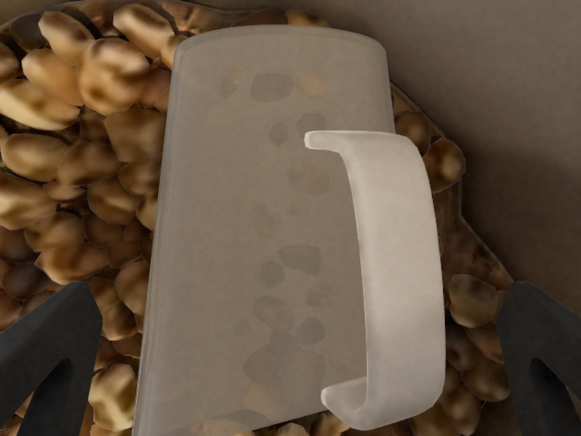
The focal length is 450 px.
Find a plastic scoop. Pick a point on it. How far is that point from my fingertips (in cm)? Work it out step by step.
Where the fingertips would meet: at (299, 299), depth: about 9.8 cm
Plastic scoop: at (268, 272), depth: about 8.2 cm
Forward = object depth - fingertip depth = 8.2 - 9.8 = -1.6 cm
Right of the fingertips: about -0.6 cm
Down from the fingertips: about -0.8 cm
Straight-line distance = sqrt(forward^2 + right^2 + down^2) = sqrt((-1.6)^2 + (-0.6)^2 + (-0.8)^2) = 1.9 cm
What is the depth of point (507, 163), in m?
0.121
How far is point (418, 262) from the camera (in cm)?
6.9
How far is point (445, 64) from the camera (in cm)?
11.0
